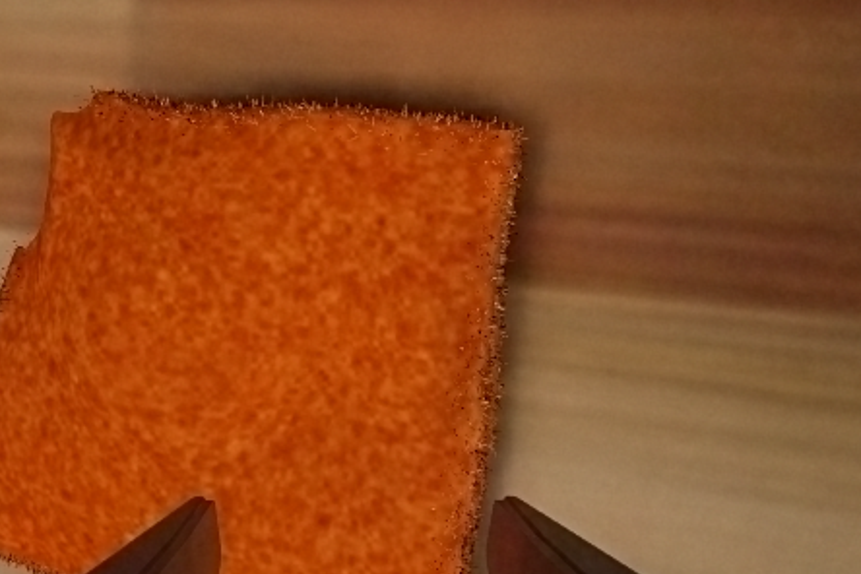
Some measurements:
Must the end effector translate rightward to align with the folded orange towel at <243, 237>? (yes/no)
No
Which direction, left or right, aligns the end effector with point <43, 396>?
Left
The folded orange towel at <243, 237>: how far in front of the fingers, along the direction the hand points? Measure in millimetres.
55 mm
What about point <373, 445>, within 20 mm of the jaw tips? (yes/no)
No
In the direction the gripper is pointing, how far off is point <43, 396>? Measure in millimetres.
53 mm
